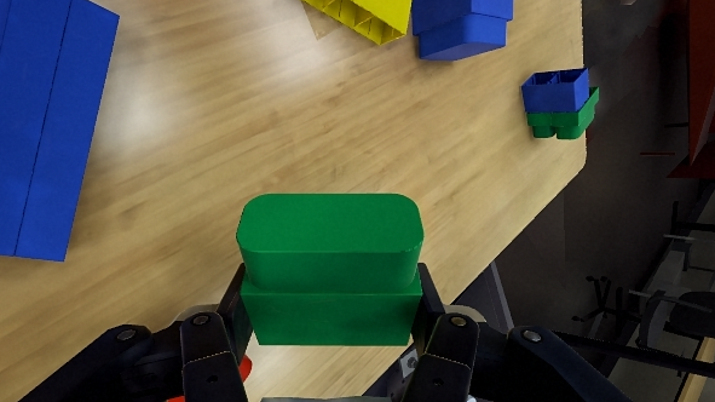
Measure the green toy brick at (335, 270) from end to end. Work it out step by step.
True size ≈ 5.7 cm
Endpoints: (245, 270), (418, 270)
Apparent size = 418 - 245 = 173 px
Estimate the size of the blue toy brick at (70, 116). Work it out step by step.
True size ≈ 12.6 cm
Endpoints: (39, 258), (96, 3)
Apparent size = √((96 - 39)² + (258 - 3)²) = 261 px
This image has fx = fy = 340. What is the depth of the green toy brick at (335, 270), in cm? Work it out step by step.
Distance = focal length × true size / apparent size = 340 × 5.7 / 173 = 11.2 cm
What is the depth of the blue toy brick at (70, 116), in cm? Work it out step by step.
Distance = focal length × true size / apparent size = 340 × 12.6 / 261 = 16.4 cm
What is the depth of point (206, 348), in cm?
8.9
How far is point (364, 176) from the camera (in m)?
0.319
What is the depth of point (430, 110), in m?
0.355
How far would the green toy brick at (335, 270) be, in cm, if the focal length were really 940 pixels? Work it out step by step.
Distance = focal length × true size / apparent size = 940 × 5.7 / 173 = 31.0 cm
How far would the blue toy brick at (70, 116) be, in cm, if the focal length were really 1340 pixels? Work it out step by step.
Distance = focal length × true size / apparent size = 1340 × 12.6 / 261 = 64.7 cm
